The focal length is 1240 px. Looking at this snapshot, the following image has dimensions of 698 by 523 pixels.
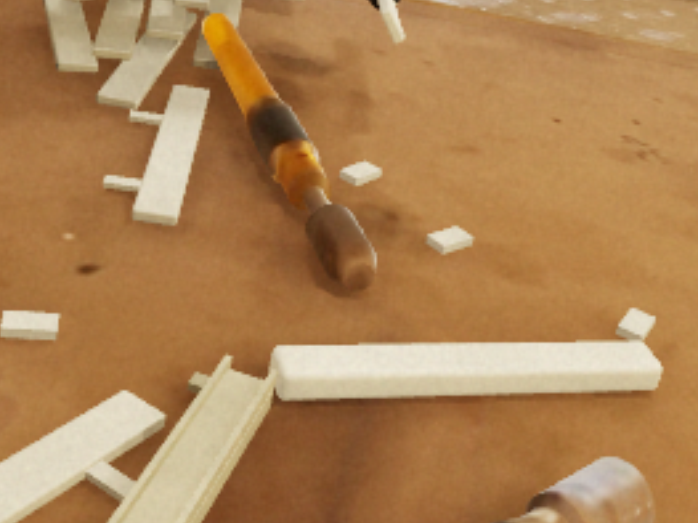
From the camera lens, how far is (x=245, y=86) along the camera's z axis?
387mm

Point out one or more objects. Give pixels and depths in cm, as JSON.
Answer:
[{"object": "white tabbed strip", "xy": [181, 104], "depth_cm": 38.1}]

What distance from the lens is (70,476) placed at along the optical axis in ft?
0.76

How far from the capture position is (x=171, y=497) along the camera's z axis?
22.6cm

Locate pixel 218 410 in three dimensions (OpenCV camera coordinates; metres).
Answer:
(-0.025, 0.029, 0.249)

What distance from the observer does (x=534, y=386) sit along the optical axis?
0.28 metres

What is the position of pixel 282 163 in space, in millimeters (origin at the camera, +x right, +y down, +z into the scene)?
(-19, -27, 347)

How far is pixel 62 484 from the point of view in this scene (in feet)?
0.76

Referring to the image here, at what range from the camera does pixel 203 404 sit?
0.25m

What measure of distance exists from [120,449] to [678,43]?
14.12 inches

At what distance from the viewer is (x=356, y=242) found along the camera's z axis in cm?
30.8

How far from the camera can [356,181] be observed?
0.36m

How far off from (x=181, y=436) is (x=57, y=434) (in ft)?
0.08

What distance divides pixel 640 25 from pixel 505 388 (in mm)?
302
